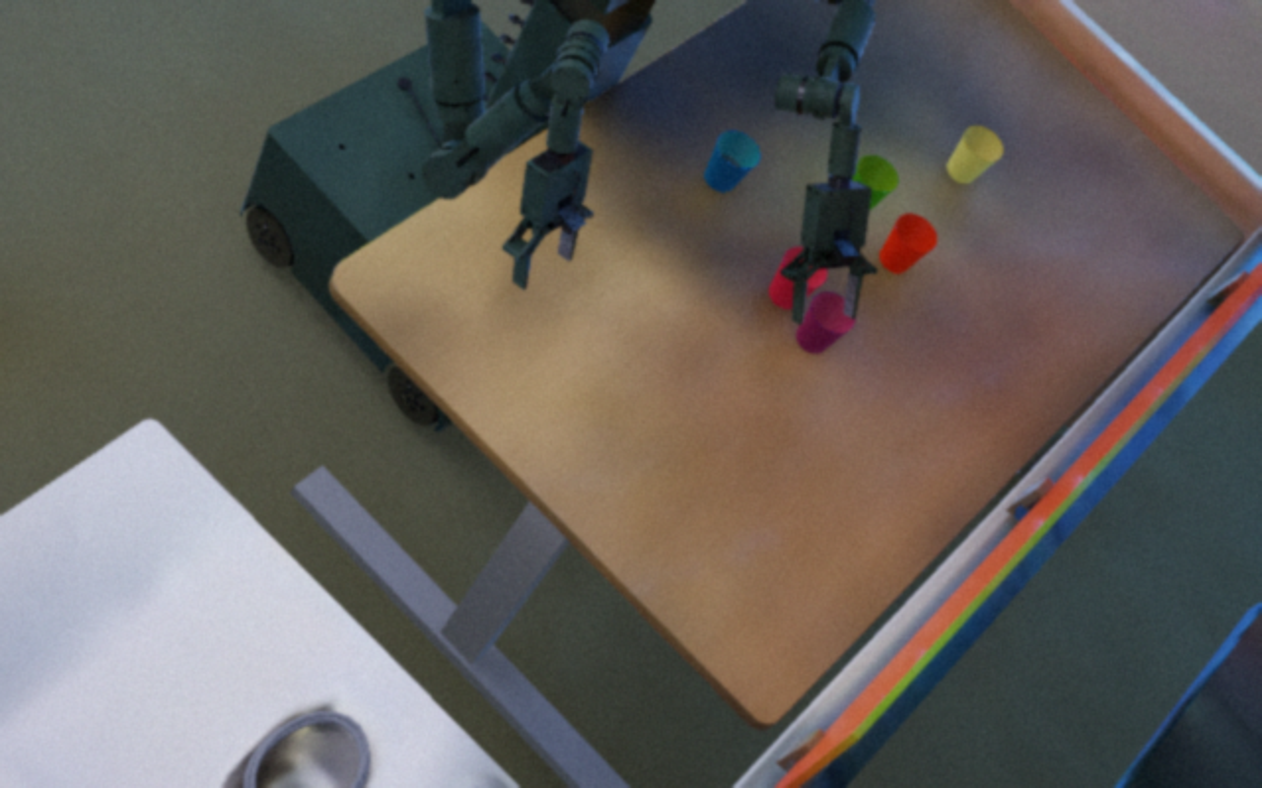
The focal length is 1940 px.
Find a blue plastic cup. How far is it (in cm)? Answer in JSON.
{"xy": [728, 162], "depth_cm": 311.8}
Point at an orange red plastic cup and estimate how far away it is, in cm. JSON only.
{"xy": [898, 251], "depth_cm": 318.9}
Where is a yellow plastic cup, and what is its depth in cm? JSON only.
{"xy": [981, 138], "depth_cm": 339.3}
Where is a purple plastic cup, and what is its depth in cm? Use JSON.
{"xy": [833, 322], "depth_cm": 309.3}
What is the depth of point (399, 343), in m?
2.822
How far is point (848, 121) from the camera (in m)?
2.856
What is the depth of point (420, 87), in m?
3.608
